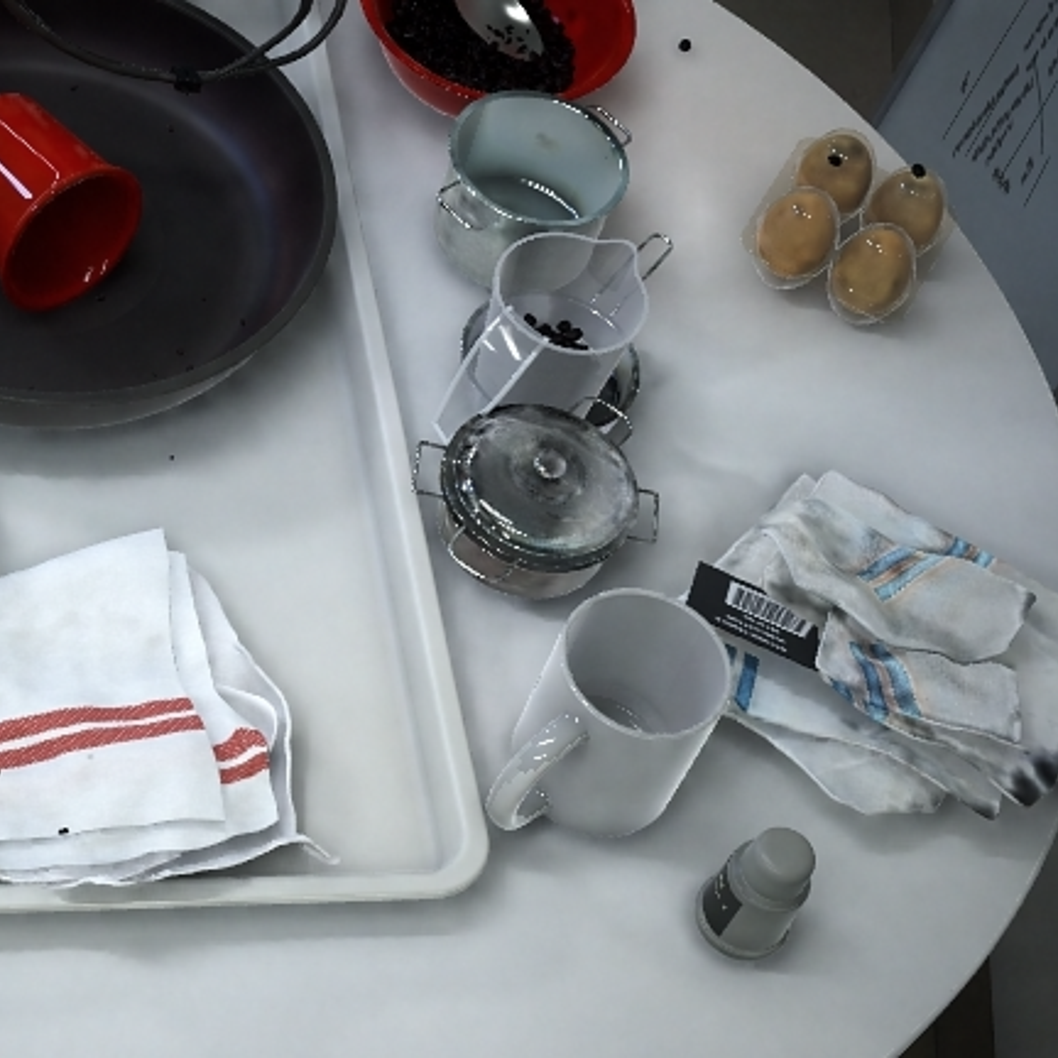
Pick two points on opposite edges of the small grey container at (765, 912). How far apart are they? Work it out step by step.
Real span ≈ 4.1 cm
Edge pixels: (727, 861), (790, 924)
Span in the image = √((790 − 727)² + (924 − 861)²) = 89 px
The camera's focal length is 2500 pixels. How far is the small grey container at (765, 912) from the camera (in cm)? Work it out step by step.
Depth = focal length × real span / span in the image = 2500 × 4.1 / 89 = 115.2 cm
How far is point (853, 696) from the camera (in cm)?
120.2
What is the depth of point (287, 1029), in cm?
111.6
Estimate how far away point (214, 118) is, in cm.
140.8
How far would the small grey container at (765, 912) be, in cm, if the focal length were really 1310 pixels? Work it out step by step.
Depth = focal length × real span / span in the image = 1310 × 4.1 / 89 = 60.3 cm
